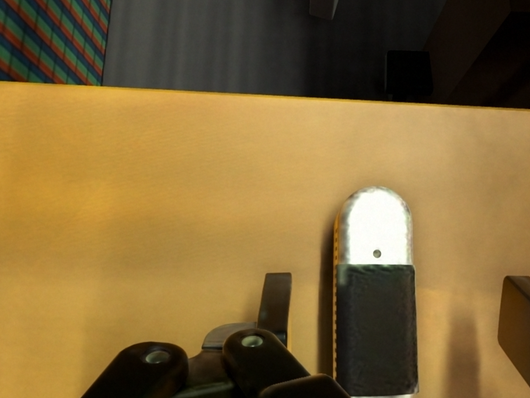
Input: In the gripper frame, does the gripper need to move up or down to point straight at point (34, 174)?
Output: Up
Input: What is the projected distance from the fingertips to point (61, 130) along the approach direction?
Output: 4.6 cm
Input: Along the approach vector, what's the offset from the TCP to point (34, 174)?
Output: 3.9 cm
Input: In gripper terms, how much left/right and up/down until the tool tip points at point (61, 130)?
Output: Left 11.3 cm, then up 4.4 cm
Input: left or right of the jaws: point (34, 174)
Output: Left
